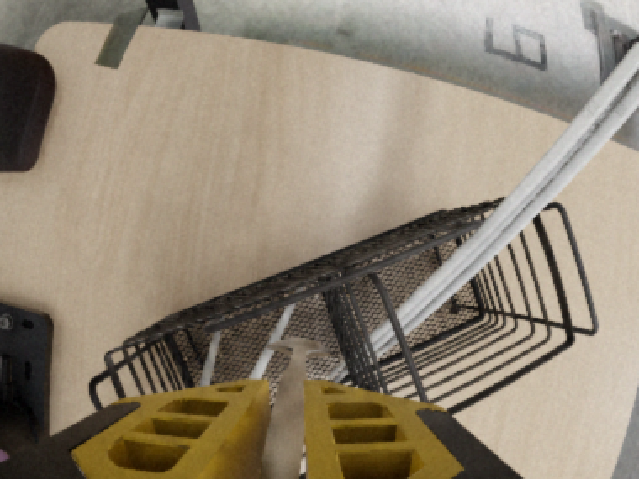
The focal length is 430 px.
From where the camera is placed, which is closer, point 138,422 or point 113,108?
point 138,422

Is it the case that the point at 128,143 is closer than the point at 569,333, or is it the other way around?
the point at 569,333

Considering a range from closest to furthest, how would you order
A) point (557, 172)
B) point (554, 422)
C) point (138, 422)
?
1. point (138, 422)
2. point (557, 172)
3. point (554, 422)

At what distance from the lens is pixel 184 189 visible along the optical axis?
0.928 ft

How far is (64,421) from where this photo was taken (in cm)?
26.5

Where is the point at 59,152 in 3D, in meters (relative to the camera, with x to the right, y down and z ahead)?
(-0.192, -0.064, 0.272)

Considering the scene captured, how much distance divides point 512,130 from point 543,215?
75 mm

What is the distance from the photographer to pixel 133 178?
10.97 inches

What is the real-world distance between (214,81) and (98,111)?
0.090 m

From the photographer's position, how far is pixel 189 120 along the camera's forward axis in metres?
0.285

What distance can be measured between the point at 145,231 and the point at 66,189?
2.78 inches

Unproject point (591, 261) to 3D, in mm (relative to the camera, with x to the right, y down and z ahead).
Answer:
(237, 20, 323)

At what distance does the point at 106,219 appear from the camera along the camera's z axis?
27.5 cm

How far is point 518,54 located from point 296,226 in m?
1.019

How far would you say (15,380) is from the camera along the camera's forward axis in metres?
0.248

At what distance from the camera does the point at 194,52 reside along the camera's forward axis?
0.940ft

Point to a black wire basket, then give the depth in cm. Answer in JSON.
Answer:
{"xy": [458, 222], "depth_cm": 17.2}

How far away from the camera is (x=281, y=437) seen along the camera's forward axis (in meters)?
0.093
